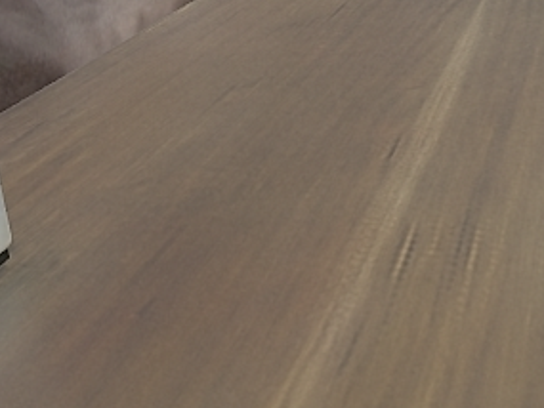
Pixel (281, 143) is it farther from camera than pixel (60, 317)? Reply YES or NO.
YES

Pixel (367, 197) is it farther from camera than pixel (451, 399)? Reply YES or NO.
YES

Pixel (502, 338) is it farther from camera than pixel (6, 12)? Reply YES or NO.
NO

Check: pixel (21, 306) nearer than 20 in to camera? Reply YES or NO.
YES

